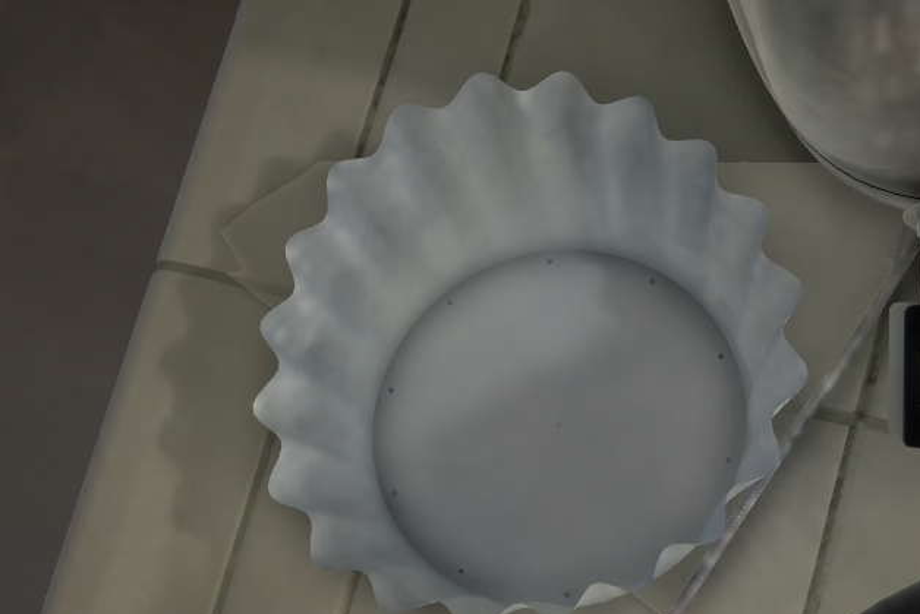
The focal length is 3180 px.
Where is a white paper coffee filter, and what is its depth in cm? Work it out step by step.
Position in the image: (529, 257)
Edges: (355, 569), (654, 115)
Size in pixels = √((654 − 355)² + (569 − 115)²) = 544 px
Physical size ≈ 12.8 cm
Distance = focal length × physical size / size in pixels = 3180 × 12.8 / 544 = 74.8 cm
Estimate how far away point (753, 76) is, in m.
0.81
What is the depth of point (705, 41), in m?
0.81
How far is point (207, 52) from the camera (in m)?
1.85
